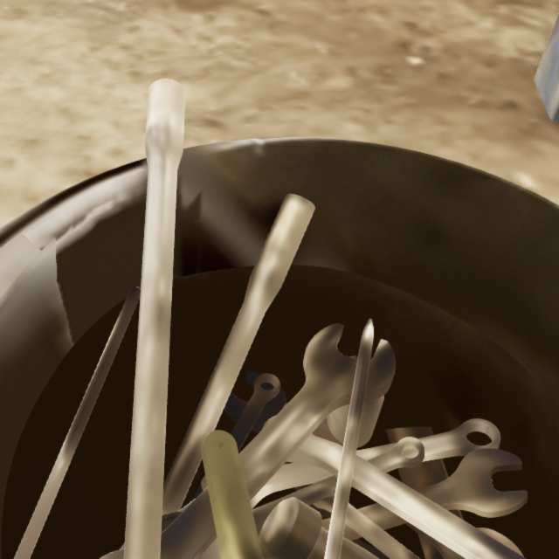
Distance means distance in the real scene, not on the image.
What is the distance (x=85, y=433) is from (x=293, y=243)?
0.140 metres

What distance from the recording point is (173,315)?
0.463m

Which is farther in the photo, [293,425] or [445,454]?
[445,454]

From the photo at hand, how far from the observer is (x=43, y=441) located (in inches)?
16.18

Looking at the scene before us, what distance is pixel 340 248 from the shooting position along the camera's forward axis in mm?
478

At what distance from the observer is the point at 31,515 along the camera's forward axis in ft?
1.372

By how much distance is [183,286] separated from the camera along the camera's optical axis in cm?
45.4

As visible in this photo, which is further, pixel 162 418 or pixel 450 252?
pixel 450 252

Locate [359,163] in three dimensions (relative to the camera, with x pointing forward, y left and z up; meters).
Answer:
(0.453, -0.039, 0.057)

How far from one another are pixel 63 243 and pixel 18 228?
21 mm

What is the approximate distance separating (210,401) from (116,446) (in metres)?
0.070

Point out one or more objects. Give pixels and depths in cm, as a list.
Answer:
- olive-yellow flat bar (232, 536): 37.4 cm
- long metal rod (179, 477): 42.5 cm
- grey open spanner (477, 476): 43.7 cm
- long steel socket bar (167, 128): 42.2 cm

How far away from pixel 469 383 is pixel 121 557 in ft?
0.657

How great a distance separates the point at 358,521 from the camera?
42.8cm

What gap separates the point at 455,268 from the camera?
46.6cm

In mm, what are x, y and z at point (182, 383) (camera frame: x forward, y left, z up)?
(499, 52, -56)

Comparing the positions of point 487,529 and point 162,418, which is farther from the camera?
point 487,529

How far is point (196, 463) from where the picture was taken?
0.428 m
